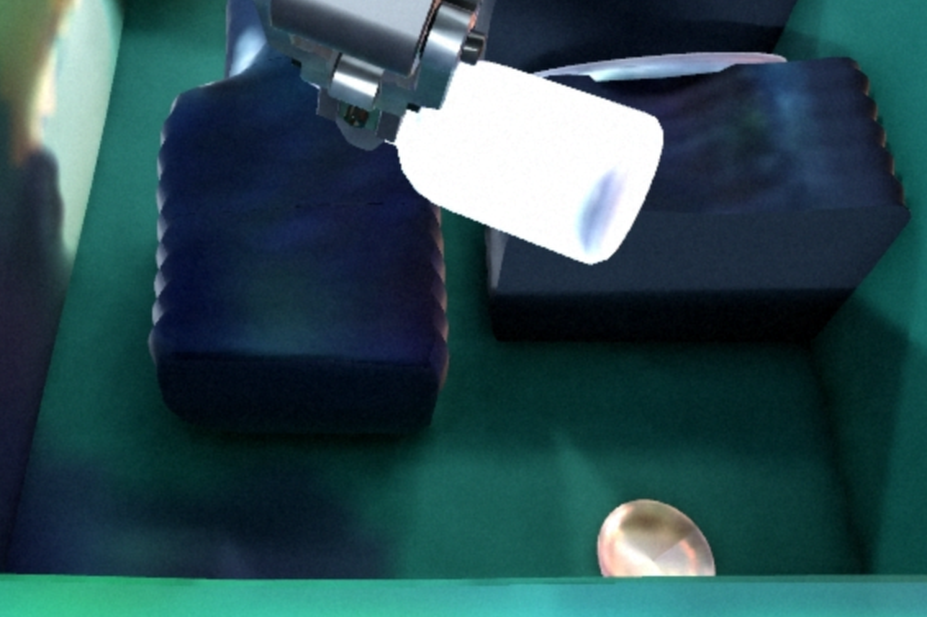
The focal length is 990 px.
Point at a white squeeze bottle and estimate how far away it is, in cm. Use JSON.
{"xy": [560, 171], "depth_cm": 23.1}
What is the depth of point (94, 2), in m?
0.548
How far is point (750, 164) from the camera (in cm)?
39.0
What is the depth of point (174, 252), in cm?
41.2
